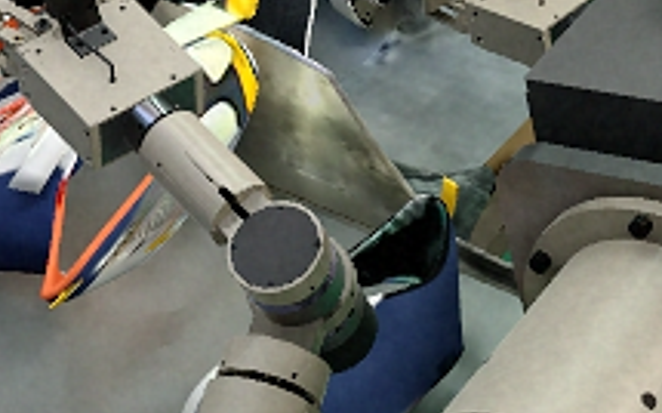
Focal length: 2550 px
**Question:** what is distance of the spot at x=346, y=112 to the camera
Give it in metres.
**Answer:** Roughly 1.88 metres from the viewpoint.

**Question:** Find the depth of the orange lined shoe @ x=16, y=195. Give it in metres.
**Answer:** Somewhere near 1.84 metres.

**Question:** From the camera's point of view, which is nearer: the spot at x=620, y=155 or the spot at x=13, y=399?
**Answer:** The spot at x=620, y=155 sits closer.

**Question:** From the camera, how far is the spot at x=611, y=229 (metres)?
**Answer:** That's 1.21 metres.

**Question:** Between the spot at x=620, y=155 and the spot at x=13, y=399, what's the distance (metres)?
**Answer:** 0.68 metres

